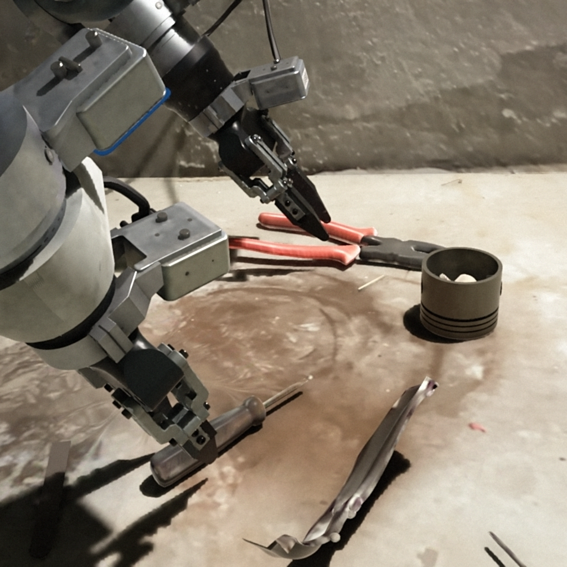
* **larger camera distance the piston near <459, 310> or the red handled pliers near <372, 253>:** the red handled pliers
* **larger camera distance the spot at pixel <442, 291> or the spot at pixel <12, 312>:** the spot at pixel <442, 291>
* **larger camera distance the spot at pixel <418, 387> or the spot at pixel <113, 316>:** the spot at pixel <418, 387>
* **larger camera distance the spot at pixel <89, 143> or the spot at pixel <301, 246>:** the spot at pixel <301, 246>
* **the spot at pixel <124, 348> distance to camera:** 13.9 inches
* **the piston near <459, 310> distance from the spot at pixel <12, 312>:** 14.4 inches
